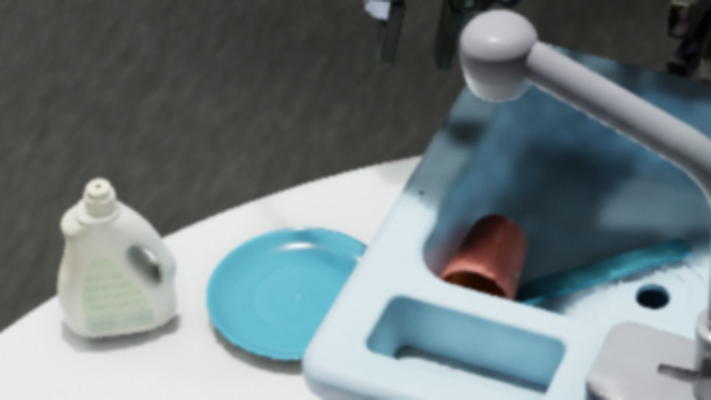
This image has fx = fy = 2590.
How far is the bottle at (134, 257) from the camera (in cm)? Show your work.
True size ≈ 6.0 cm
Endpoints: (61, 257), (175, 257)
Size in the image = 175 - 61 = 114 px
Distance from the camera = focal length · true size / size in the image = 2590 · 6.0 / 114 = 136.3 cm
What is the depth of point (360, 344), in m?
1.237
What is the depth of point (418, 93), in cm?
316.1
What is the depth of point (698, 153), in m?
1.100
